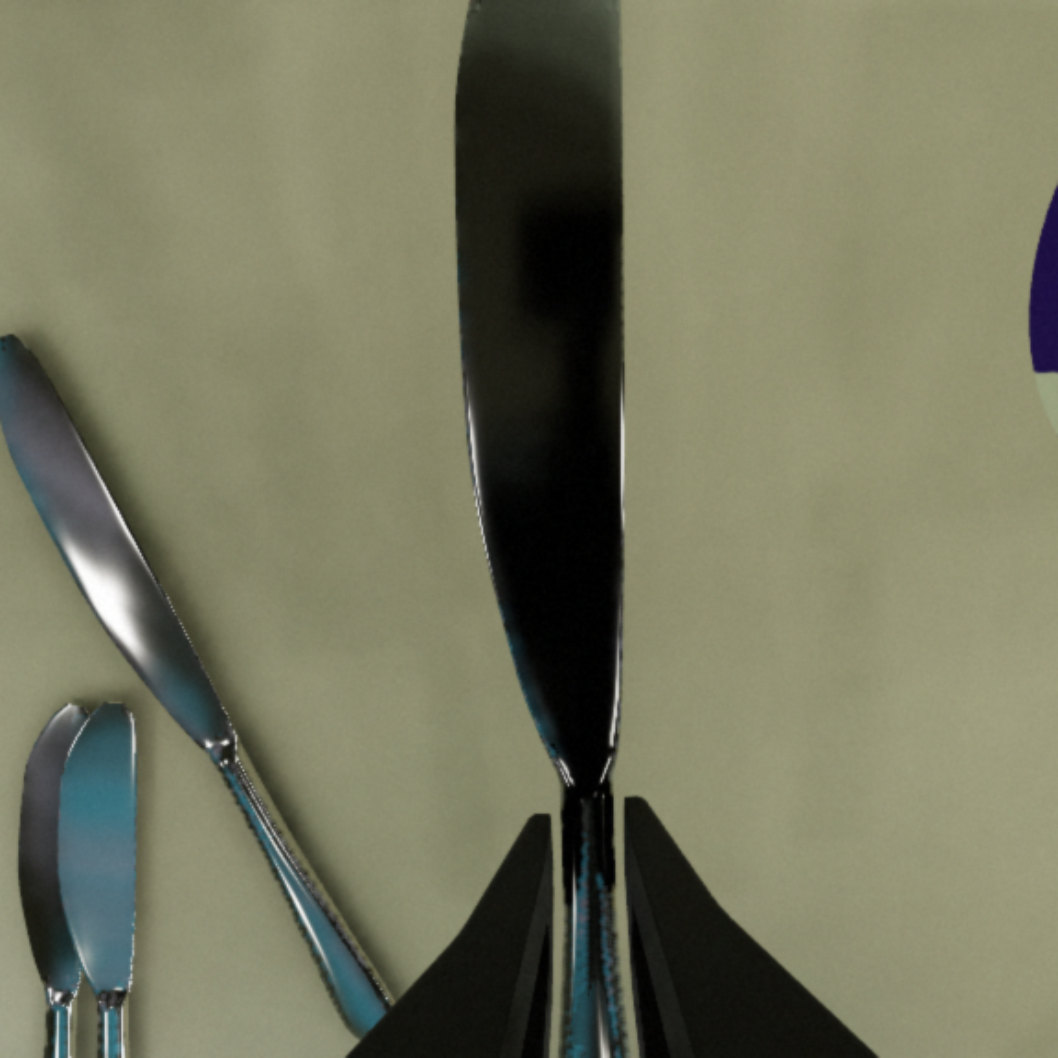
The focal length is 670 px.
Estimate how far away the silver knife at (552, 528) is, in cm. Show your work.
Actual span ≈ 1.8 cm
Edge pixels: (481, 529), (624, 528)
Apparent span = √((624 − 481)² + (529 − 528)²) = 143 px
Distance from the camera = focal length × actual span / apparent span = 670 × 1.8 / 143 = 8.4 cm
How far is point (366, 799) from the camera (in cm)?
18.7
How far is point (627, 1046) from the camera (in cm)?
11.7
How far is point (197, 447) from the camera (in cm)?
15.3
